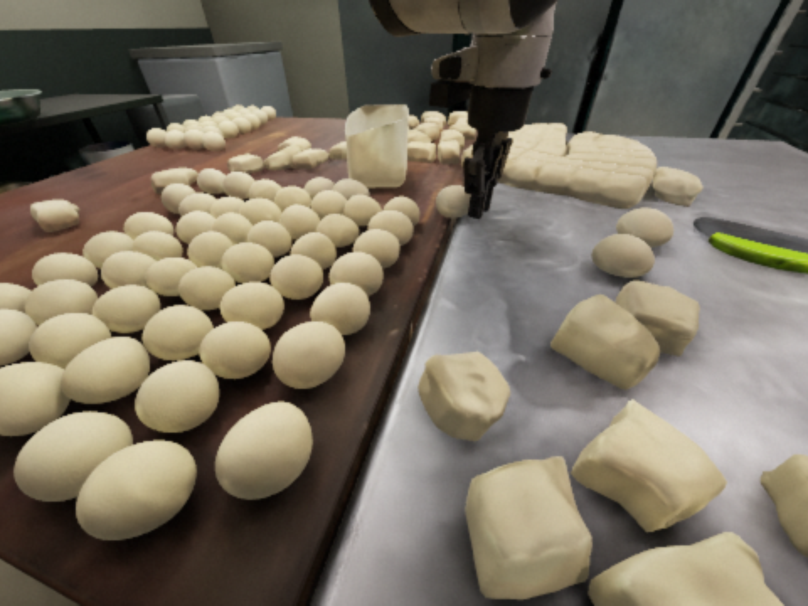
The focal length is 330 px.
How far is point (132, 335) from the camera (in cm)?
34.7
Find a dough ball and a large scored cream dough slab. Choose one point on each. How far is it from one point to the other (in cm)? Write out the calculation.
Dough ball: pixel (251, 473), depth ≈ 19.3 cm
Large scored cream dough slab: pixel (606, 179), depth ≈ 53.6 cm
Offset in the image plane ≈ 52.6 cm
Depth offset = 53.6 - 19.3 = 34.3 cm
Total distance = √(offset in the image plane² + depth offset²) = √(52.6² + 34.3²) = 62.8 cm
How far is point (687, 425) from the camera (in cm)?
24.6
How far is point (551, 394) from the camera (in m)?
0.270
